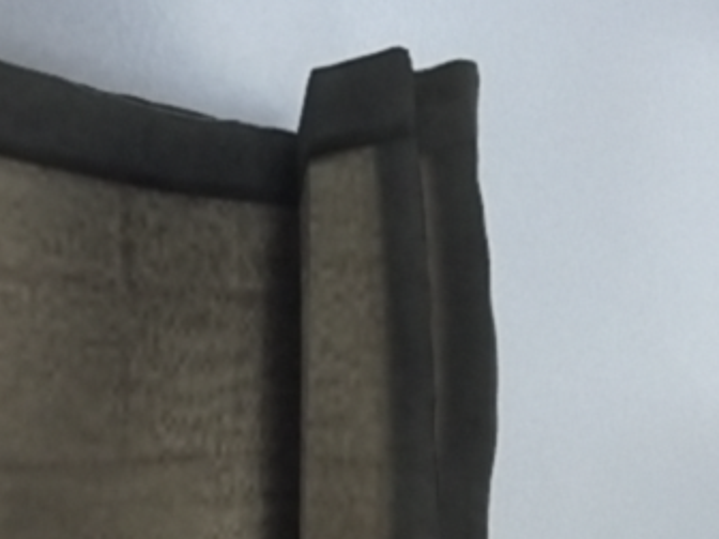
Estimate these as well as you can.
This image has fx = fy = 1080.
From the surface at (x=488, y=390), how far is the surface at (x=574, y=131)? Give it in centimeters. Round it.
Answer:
18
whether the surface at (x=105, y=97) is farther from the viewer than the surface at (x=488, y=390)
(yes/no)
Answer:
yes
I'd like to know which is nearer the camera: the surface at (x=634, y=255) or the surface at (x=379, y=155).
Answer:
surface at (x=379, y=155)
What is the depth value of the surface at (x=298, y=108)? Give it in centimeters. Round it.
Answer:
26
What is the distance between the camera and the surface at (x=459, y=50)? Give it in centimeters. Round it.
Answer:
30
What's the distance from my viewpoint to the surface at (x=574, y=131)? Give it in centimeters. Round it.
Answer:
34
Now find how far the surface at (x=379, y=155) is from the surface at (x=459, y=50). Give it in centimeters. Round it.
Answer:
12
